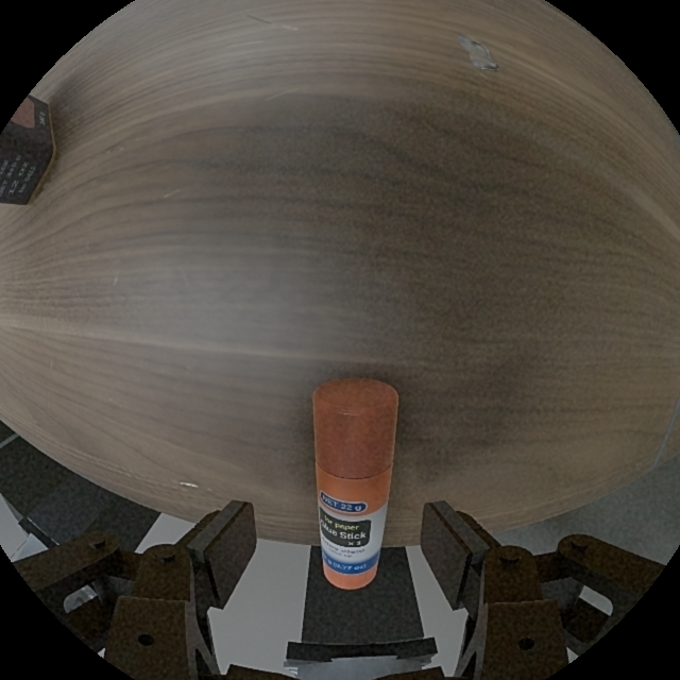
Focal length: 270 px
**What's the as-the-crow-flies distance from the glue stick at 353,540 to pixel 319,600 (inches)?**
11 inches

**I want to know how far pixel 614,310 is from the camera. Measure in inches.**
4 inches

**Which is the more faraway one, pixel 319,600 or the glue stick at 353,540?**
Pixel 319,600

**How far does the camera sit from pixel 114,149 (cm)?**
8 centimeters

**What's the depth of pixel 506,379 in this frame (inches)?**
4 inches

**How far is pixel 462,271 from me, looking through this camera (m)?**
0.09 meters

